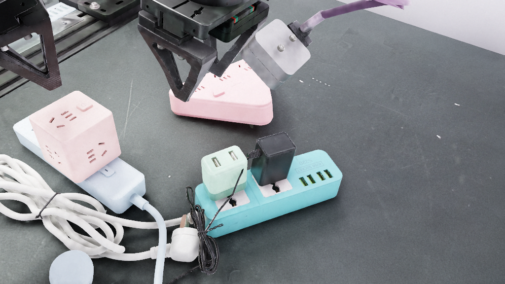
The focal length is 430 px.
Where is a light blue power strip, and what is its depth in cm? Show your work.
Location: (117, 187)
Endpoints: (103, 204), (131, 166)
Size in pixels = √((131 - 103)² + (204 - 166)²) = 47 px
Actual size ≈ 4.8 cm
Depth = focal length × actual size / size in pixels = 430 × 4.8 / 47 = 43.9 cm
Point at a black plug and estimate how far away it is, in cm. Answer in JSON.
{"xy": [277, 150], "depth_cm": 42.9}
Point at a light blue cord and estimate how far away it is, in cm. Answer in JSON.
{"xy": [157, 215], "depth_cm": 43.0}
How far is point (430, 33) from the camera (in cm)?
77.4
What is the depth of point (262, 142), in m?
0.433
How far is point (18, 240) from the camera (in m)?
0.428
